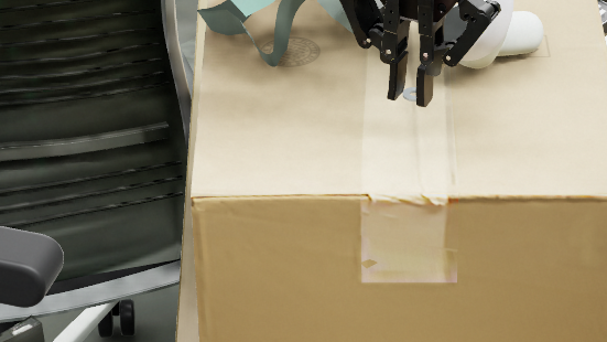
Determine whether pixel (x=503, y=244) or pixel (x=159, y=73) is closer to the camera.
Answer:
pixel (x=503, y=244)
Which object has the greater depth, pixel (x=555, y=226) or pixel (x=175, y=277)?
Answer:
pixel (x=175, y=277)
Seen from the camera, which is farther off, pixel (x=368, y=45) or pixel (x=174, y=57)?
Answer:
pixel (x=174, y=57)
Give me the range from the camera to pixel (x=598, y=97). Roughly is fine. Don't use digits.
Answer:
six feet
